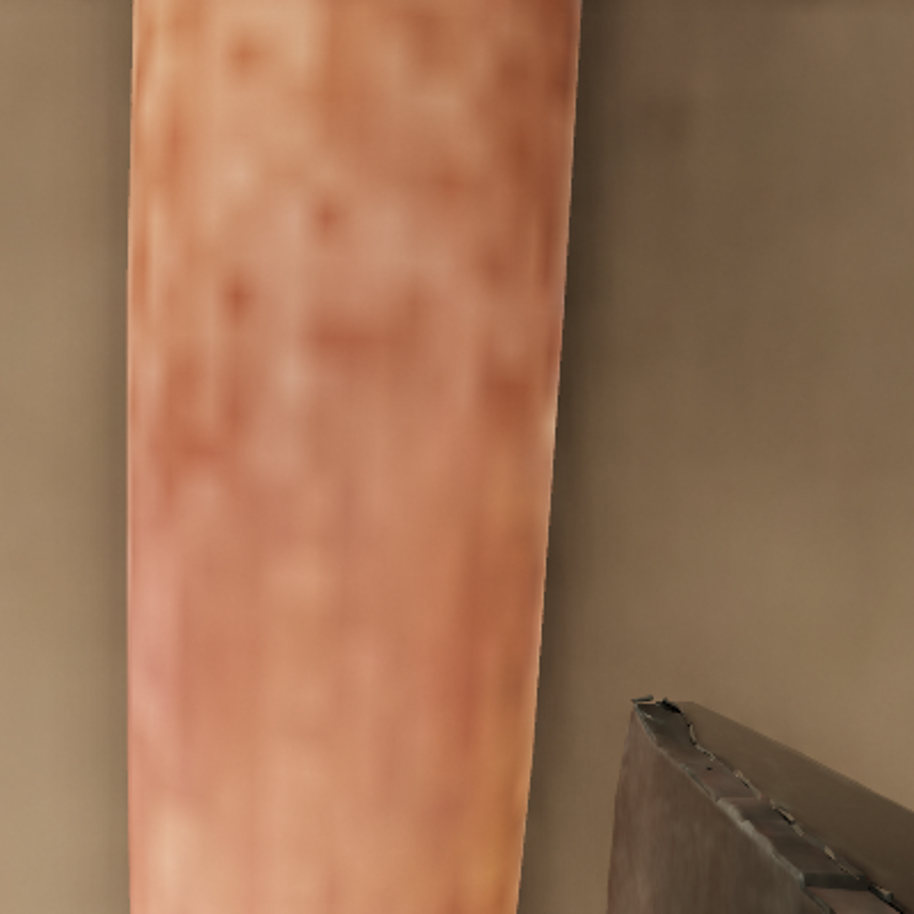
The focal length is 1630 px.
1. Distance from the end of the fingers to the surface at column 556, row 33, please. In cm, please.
5 centimetres
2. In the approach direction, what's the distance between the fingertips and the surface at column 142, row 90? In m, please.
0.02 metres
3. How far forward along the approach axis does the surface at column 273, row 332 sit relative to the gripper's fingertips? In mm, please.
10 millimetres
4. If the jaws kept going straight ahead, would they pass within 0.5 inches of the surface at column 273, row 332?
No
